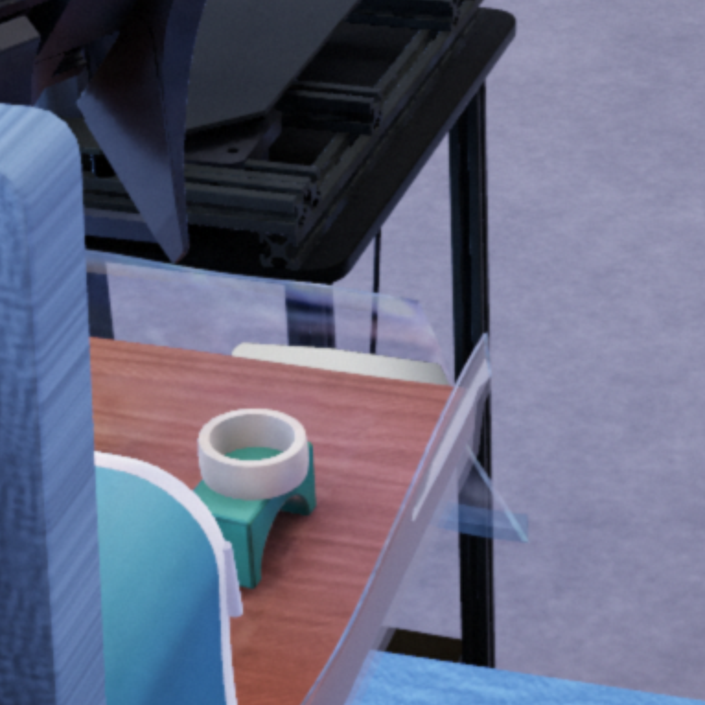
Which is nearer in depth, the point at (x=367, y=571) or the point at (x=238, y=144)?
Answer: the point at (x=367, y=571)
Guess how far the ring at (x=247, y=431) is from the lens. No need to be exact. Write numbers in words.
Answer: eighty-nine centimetres
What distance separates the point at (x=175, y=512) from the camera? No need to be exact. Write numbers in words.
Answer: sixty-six centimetres
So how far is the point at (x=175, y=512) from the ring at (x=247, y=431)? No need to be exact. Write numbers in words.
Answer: twenty-three centimetres
